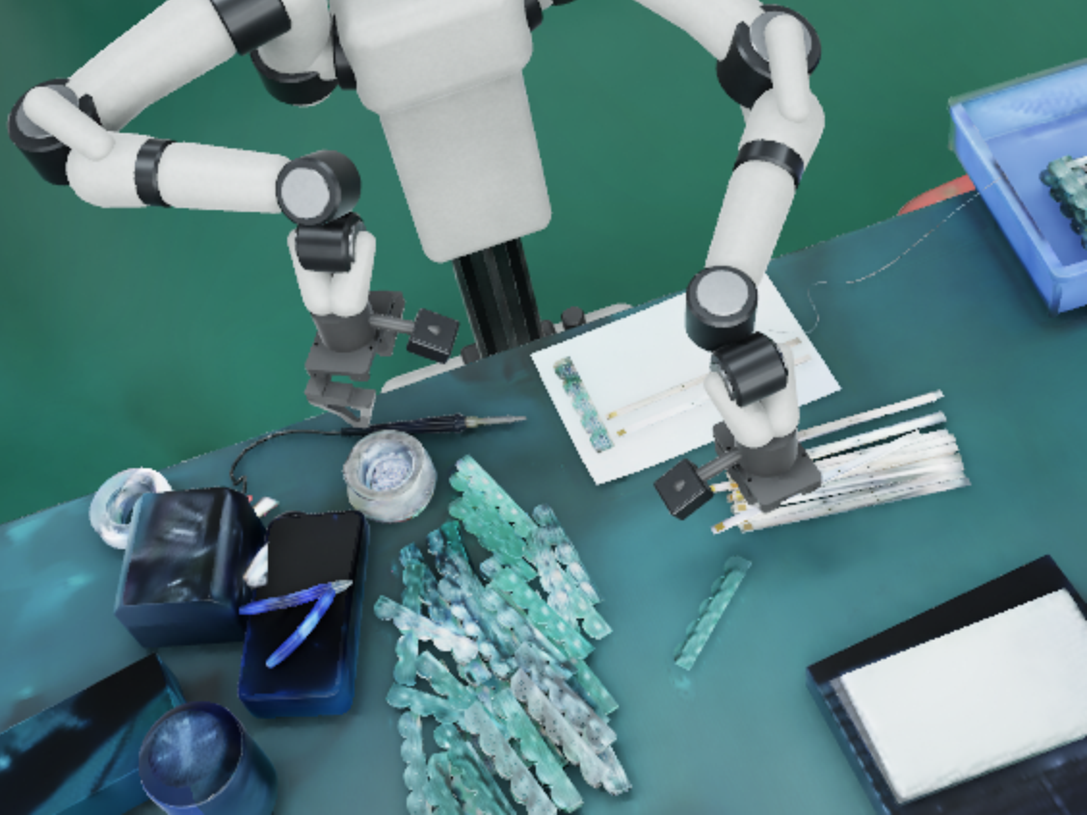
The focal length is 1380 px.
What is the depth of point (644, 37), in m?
3.045
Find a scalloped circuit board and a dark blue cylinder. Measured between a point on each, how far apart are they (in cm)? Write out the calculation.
Scalloped circuit board: pixel (480, 723), depth ≈ 132.6 cm
Dark blue cylinder: pixel (212, 769), depth ≈ 124.1 cm
Gap in the image plane ≈ 24.2 cm
Depth gap = 132.6 - 124.1 = 8.5 cm
Total distance = √(gap in the image plane² + depth gap²) = √(24.2² + 8.5²) = 25.6 cm
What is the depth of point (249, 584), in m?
1.436
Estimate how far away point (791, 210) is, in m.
2.660
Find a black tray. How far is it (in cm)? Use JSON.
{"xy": [1057, 785], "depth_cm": 117.3}
